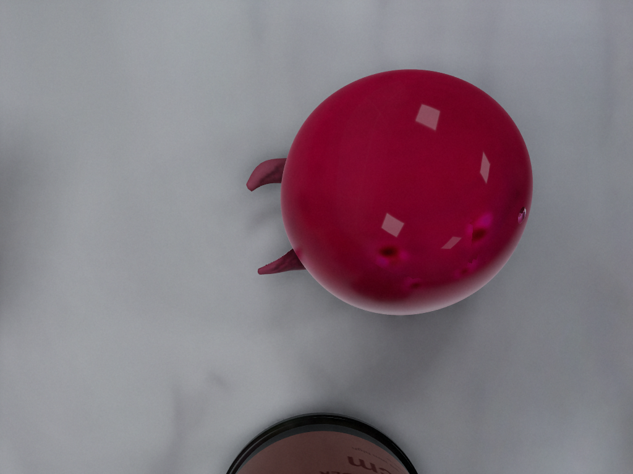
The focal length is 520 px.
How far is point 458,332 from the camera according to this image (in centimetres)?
21.2

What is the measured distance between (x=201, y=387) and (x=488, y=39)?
184 mm

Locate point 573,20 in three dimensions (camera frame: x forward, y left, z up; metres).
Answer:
(0.217, -0.106, 0.090)

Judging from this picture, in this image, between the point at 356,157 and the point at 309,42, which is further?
the point at 309,42

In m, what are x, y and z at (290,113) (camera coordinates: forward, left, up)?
(0.214, 0.010, 0.051)

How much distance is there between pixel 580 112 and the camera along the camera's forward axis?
216 millimetres

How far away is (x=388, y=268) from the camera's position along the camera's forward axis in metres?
0.145

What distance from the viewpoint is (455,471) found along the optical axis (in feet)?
0.689

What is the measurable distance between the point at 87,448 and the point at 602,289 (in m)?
0.217

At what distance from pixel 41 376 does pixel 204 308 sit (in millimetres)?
70

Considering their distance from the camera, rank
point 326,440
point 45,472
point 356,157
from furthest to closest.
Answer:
point 45,472 > point 326,440 > point 356,157

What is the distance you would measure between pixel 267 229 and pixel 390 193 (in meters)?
0.086

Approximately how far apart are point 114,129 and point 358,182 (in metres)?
0.123

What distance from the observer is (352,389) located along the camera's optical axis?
21.1cm

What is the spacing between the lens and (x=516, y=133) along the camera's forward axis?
0.497ft

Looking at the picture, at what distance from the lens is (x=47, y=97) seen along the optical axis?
0.700 ft

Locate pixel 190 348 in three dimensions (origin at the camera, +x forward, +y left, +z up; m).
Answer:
(0.211, 0.051, -0.045)

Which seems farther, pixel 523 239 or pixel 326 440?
pixel 523 239

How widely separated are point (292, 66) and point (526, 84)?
0.318 ft

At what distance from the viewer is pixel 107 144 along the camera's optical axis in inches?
8.39

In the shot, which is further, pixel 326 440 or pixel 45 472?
pixel 45 472

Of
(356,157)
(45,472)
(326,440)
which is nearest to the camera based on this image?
(356,157)

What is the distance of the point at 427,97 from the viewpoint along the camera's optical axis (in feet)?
0.469
